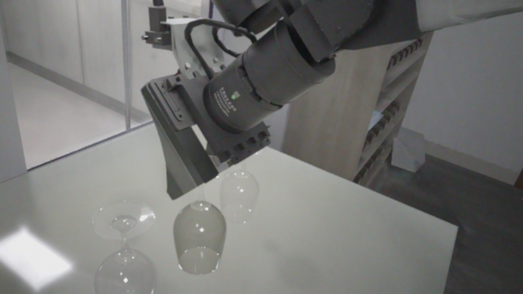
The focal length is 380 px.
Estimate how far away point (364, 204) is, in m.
0.625
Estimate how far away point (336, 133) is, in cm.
150.9
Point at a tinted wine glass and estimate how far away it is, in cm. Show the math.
Position in the image: (208, 223)
Opposite edges: (172, 229), (226, 229)
Size in the image = 226 - 172 = 54 px
True size: about 5.8 cm
Distance from the camera = focal length * true size / size in the image = 380 * 5.8 / 54 = 40.8 cm
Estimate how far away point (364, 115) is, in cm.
142.3
